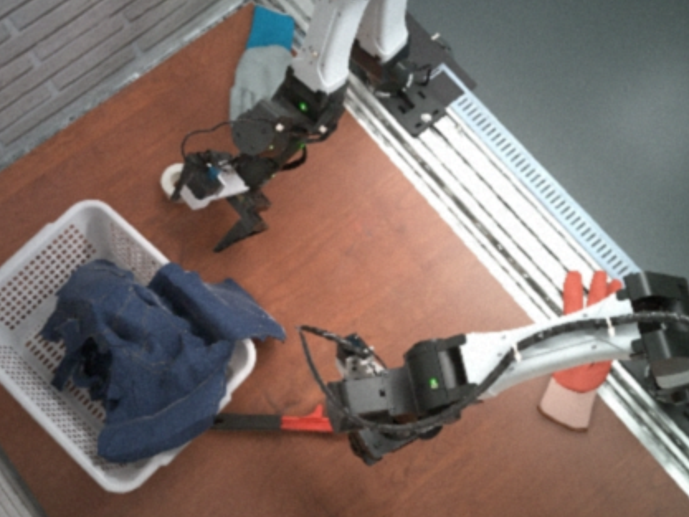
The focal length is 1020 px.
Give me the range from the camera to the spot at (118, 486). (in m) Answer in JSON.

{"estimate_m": 1.30}

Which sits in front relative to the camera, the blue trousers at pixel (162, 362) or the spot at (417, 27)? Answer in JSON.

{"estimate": "blue trousers at pixel (162, 362)"}

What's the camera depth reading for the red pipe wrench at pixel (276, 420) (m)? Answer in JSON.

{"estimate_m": 1.41}

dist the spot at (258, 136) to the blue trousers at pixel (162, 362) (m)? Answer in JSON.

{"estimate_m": 0.32}

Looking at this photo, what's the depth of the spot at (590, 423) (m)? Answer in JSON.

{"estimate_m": 1.41}

